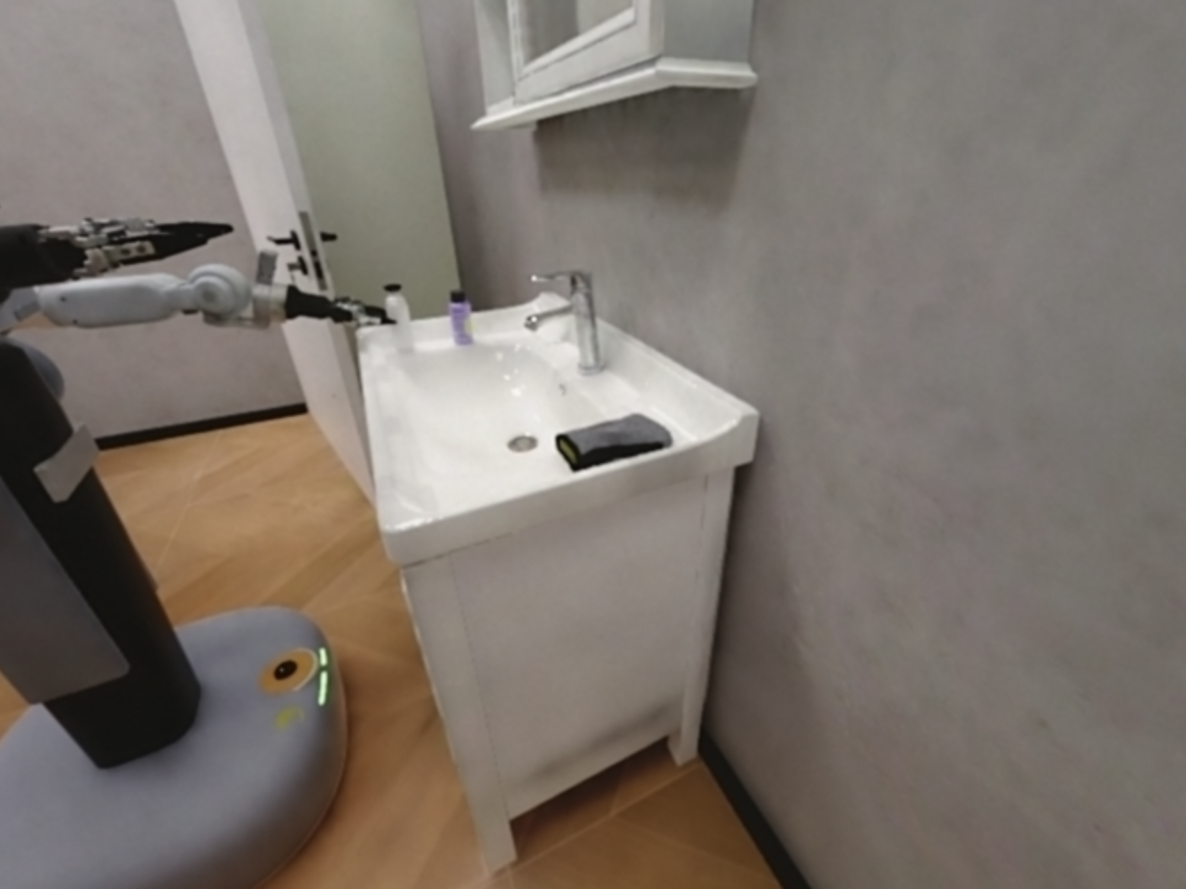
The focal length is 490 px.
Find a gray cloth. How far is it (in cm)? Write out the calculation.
Position in the image: (625, 430)
Edge pixels: (561, 454), (665, 427)
Apparent size = √((665 - 561)² + (454 - 427)²) = 107 px
True size ≈ 15.1 cm
Distance from the camera = focal length × true size / apparent size = 490 × 15.1 / 107 = 69.1 cm
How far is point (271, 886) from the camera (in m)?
0.87
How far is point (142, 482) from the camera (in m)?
2.01
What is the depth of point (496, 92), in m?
1.09
